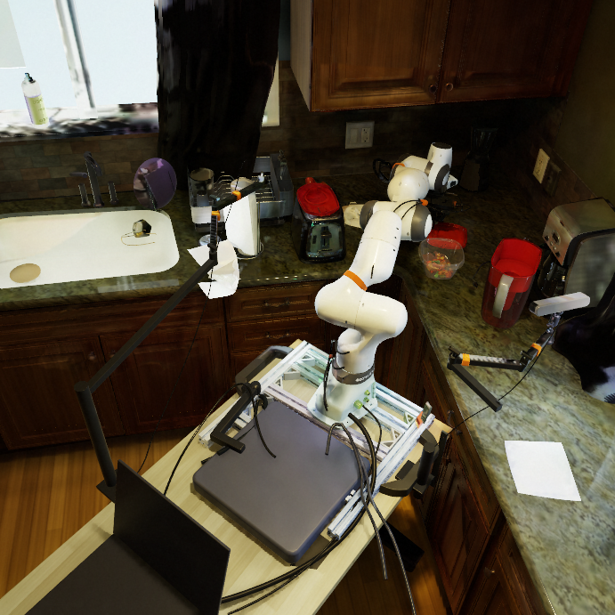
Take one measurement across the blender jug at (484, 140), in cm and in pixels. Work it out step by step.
Physical size ≈ 14.6 cm
Endpoints: (484, 118), (484, 154)
Size in the image = 154 - 118 = 36 px
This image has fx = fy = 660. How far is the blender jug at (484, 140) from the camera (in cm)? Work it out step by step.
Depth = focal length * physical size / size in the image = 660 * 14.6 / 36 = 267.7 cm
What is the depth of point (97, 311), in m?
2.253
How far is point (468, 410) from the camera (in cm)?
189.7
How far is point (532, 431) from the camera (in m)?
1.853
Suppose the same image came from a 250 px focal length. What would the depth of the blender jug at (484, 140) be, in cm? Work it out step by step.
Depth = focal length * physical size / size in the image = 250 * 14.6 / 36 = 101.4 cm
